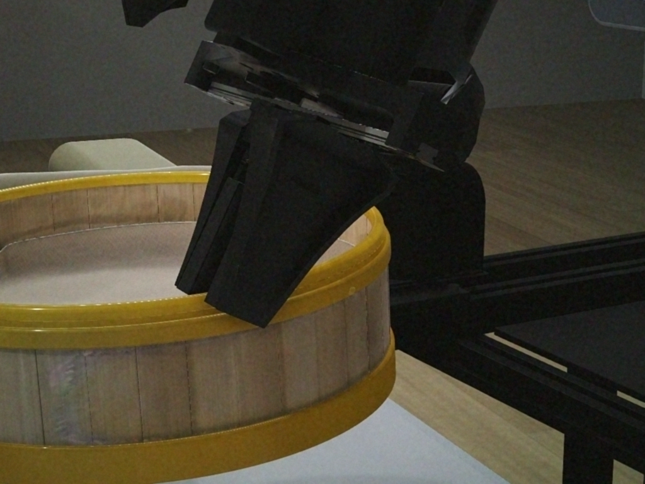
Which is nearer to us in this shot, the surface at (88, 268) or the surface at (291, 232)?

surface at (291, 232)

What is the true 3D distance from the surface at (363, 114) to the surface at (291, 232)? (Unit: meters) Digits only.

0.050

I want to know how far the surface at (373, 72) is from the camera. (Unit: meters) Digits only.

0.540

